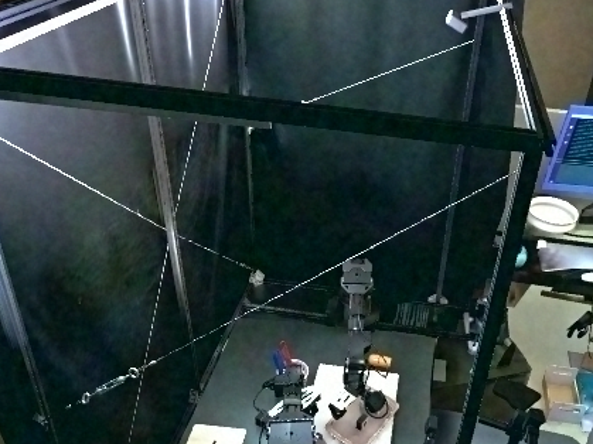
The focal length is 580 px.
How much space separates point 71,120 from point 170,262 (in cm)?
57.1

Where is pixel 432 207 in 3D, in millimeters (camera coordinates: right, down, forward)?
(501, -54, 2027)

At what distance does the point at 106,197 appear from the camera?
1.249 metres

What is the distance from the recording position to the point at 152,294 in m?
1.545

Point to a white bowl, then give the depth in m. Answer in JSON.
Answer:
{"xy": [558, 214], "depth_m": 2.389}

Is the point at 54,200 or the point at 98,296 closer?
the point at 54,200

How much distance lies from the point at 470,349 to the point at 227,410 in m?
1.002

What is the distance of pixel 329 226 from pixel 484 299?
26.61 inches

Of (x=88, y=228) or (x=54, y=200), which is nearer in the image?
(x=54, y=200)

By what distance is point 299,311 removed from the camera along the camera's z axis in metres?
2.223

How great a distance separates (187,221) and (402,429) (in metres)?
0.912

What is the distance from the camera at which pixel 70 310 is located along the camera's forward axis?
1204 millimetres

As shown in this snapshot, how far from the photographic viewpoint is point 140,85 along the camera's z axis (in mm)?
668

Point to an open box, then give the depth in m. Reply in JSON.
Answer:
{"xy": [554, 393], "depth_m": 2.766}

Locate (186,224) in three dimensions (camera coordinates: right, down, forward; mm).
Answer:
(-292, 5, 1695)

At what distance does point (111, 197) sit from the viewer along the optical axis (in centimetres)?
129.2

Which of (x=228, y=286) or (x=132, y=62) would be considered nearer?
(x=132, y=62)

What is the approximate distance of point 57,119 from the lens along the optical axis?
43.70 inches

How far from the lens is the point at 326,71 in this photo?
187.8 cm
